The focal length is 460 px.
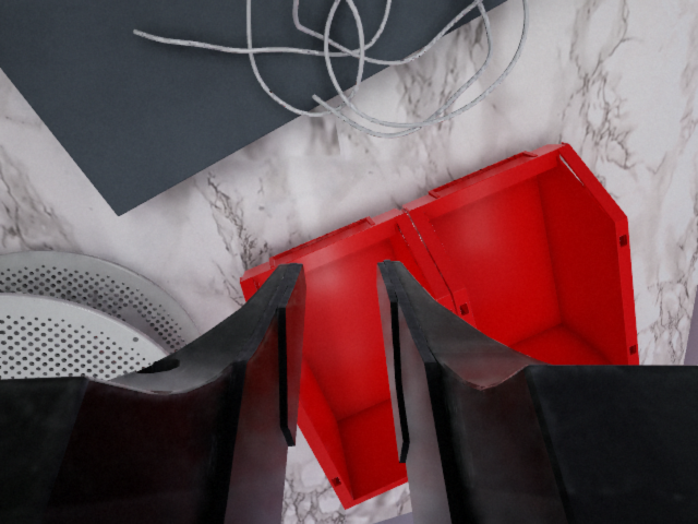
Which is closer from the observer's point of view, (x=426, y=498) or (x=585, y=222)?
(x=426, y=498)

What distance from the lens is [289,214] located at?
32.7cm

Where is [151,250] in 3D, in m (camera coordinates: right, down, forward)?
(-0.135, -0.008, 0.316)

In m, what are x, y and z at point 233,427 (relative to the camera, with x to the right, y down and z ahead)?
(-0.017, 0.025, 0.070)

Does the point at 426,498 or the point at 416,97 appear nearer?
the point at 426,498

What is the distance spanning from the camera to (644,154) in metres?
0.367

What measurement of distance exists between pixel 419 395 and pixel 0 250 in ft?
1.047

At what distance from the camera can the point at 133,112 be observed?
9.55 inches

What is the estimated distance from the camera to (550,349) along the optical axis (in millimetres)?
392

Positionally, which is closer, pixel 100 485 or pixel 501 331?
pixel 100 485

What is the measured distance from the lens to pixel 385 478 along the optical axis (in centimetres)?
34.2

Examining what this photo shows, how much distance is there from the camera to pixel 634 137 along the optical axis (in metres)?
0.359

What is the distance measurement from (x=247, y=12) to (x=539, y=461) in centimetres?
25.4

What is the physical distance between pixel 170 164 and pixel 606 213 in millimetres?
264

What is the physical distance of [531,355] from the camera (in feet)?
1.291

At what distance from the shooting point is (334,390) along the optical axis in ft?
1.280

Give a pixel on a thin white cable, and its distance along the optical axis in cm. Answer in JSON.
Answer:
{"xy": [273, 49], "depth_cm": 24.2}

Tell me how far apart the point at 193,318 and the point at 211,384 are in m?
0.295
